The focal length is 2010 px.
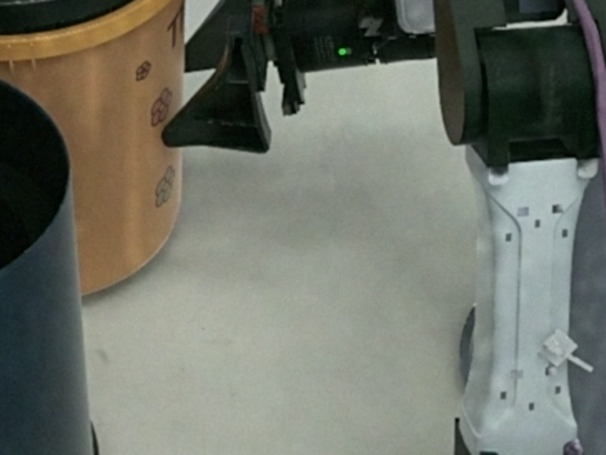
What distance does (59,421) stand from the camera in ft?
4.15

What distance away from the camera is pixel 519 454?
3.862 feet

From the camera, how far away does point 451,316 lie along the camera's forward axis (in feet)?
4.92

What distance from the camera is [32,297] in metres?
1.17

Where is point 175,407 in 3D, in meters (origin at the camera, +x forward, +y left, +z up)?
(1.425, 0.090, -0.127)

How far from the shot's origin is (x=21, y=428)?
4.025 ft

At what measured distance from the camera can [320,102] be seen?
167.9cm

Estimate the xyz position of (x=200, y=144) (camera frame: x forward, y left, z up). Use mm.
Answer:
(1429, 72, 59)

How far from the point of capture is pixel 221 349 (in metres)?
1.47

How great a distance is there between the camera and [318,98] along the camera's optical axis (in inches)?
66.24

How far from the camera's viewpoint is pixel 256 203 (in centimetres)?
158.5

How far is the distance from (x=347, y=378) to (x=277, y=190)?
20.7cm

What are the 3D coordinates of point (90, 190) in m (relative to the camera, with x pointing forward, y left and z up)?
(1.407, 0.147, 0.025)
